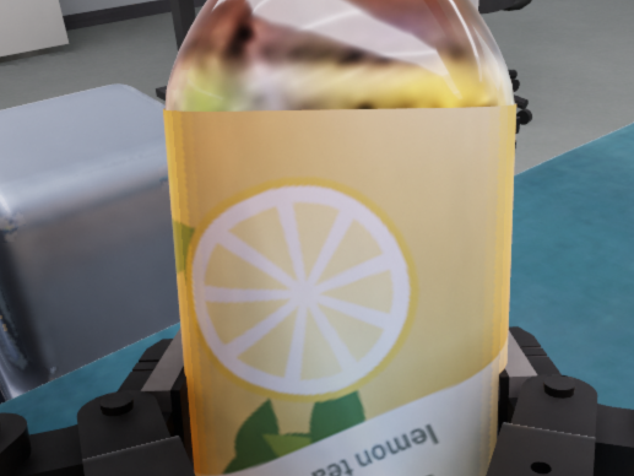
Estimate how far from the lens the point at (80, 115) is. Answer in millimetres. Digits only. 613
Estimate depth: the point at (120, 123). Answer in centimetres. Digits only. 59.4
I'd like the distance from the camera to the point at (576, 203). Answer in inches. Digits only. 19.5
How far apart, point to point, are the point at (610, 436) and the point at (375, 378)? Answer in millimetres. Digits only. 38
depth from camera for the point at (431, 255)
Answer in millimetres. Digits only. 107
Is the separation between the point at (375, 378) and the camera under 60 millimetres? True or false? false
